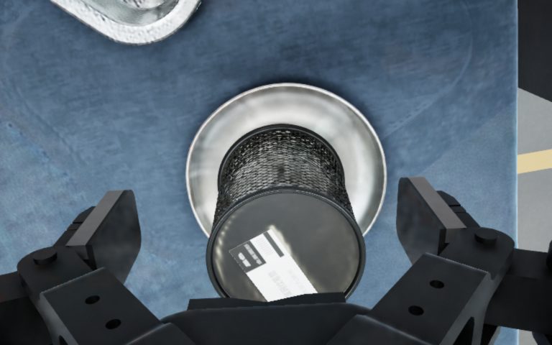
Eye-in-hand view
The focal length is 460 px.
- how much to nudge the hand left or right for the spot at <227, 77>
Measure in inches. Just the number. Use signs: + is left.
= 1.0
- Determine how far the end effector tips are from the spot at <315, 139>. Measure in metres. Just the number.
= 0.154
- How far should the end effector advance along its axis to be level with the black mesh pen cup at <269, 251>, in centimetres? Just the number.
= 6.2
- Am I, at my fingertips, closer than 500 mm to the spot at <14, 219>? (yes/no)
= Yes.
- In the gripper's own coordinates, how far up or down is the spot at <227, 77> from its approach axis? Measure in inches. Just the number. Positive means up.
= 0.6
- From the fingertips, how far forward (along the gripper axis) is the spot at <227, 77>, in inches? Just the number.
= 6.3
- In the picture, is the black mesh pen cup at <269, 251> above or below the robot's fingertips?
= Below.
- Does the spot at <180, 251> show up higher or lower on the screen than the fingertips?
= Lower.
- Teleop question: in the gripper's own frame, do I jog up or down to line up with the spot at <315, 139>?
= down
